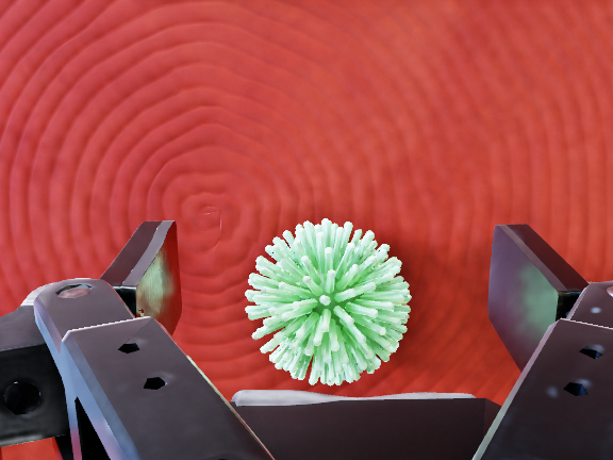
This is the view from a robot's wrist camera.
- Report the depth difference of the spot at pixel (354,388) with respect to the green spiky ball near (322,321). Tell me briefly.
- Close to 0.035 meters.
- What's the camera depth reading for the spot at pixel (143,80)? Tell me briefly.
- Its depth is about 0.175 meters.
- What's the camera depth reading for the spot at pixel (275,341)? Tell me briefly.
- That's 0.154 meters.
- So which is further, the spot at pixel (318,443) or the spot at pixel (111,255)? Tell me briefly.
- It would be the spot at pixel (111,255).
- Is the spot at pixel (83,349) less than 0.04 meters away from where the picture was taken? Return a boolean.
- false
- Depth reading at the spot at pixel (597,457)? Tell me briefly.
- About 0.063 meters from the camera.
